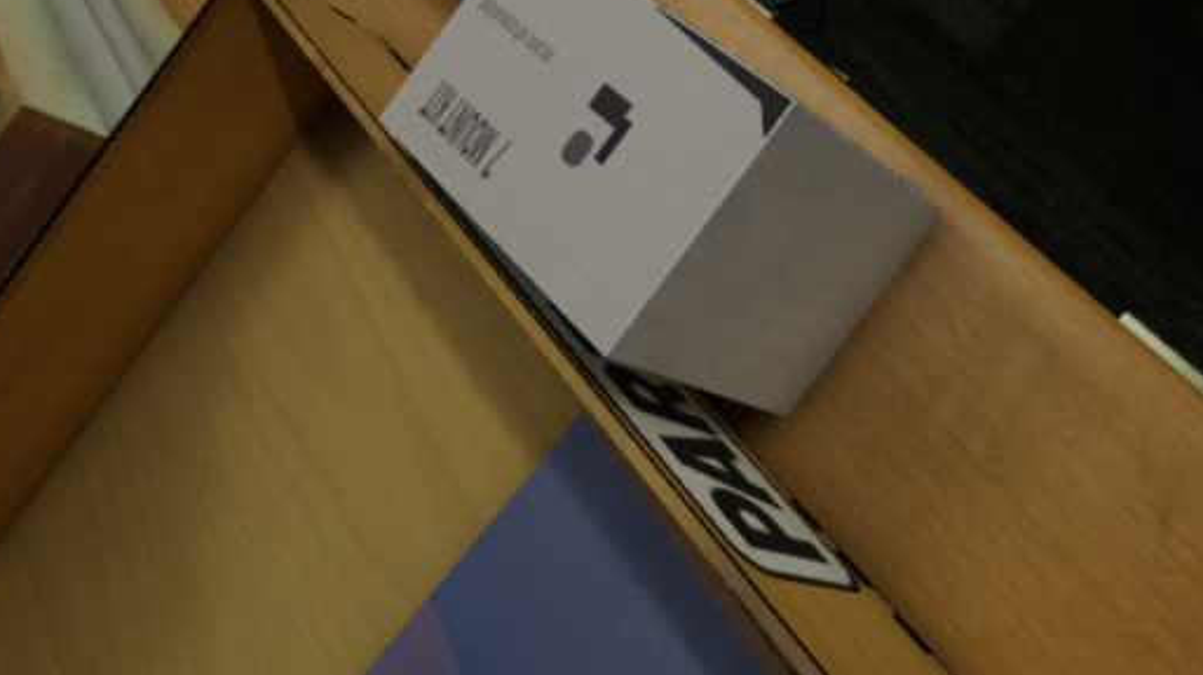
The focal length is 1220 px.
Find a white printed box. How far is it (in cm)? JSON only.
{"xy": [594, 202], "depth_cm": 32.6}
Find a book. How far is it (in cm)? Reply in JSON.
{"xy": [160, 29], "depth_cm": 61.1}
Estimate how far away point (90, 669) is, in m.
0.510
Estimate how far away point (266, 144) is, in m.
0.542
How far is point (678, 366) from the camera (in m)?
0.330
